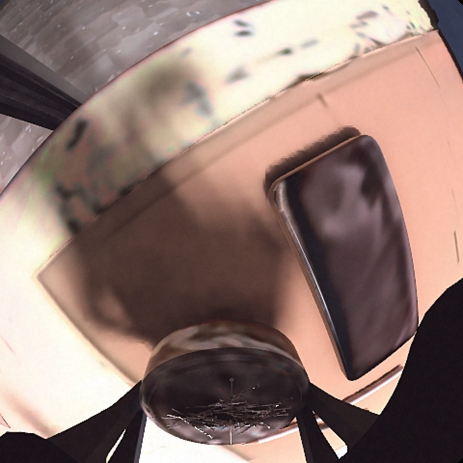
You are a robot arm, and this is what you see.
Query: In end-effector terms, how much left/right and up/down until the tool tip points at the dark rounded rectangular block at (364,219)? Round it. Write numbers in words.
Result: Eight centimetres right, nine centimetres up.
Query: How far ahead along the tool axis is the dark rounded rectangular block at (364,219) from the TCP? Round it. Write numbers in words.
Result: Two centimetres.
